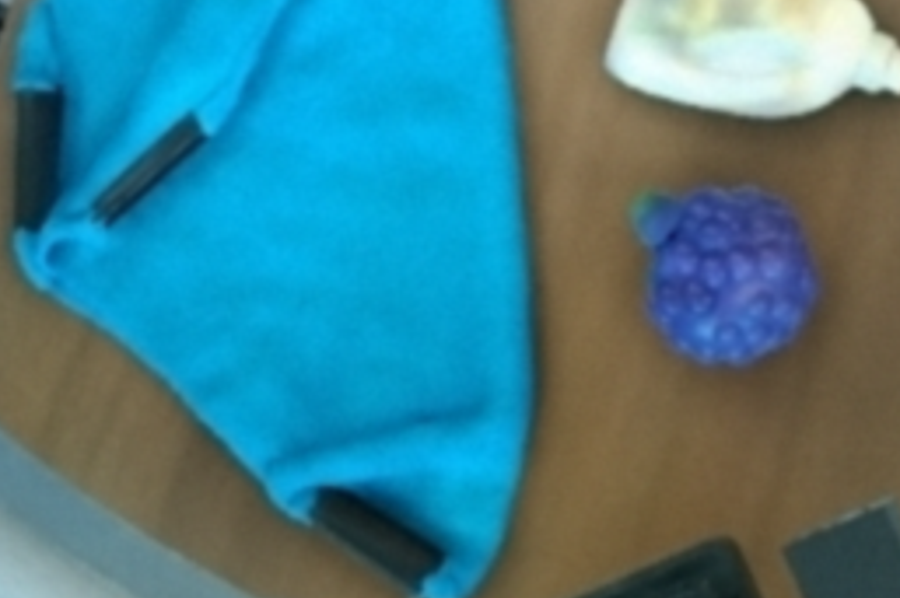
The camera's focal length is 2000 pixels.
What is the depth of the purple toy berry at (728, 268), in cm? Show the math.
True span ≈ 5.6 cm
Opposite edges: (715, 189), (745, 363)
Apparent span = sqrt((745 - 715)^2 + (363 - 189)^2) = 177 px
Depth = focal length * true span / apparent span = 2000 * 5.6 / 177 = 63.3 cm
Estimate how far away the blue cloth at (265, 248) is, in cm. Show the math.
True span ≈ 16.7 cm
Opposite edges: (17, 248), (527, 248)
Apparent span = 527 - 17 = 510 px
Depth = focal length * true span / apparent span = 2000 * 16.7 / 510 = 65.5 cm
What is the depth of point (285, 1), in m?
0.64
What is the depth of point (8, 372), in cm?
66.3
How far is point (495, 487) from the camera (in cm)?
65.4
